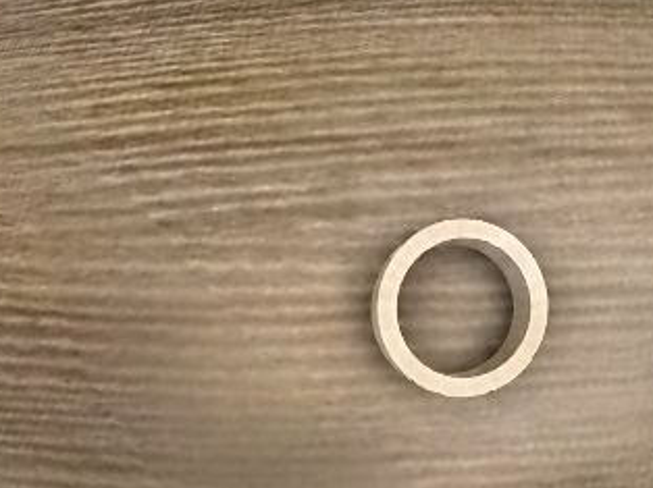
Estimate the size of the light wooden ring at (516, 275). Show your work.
True size ~ 4.1 cm
Opposite edges: (459, 218), (459, 396)
Apparent size = 396 - 218 = 178 px
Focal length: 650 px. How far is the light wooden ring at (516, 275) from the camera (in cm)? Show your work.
Depth = focal length * true size / apparent size = 650 * 4.1 / 178 = 15.0 cm
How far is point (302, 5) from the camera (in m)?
0.173
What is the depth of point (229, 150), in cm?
16.9
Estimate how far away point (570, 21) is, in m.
0.166
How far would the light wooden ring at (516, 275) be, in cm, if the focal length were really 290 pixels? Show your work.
Depth = focal length * true size / apparent size = 290 * 4.1 / 178 = 6.7 cm
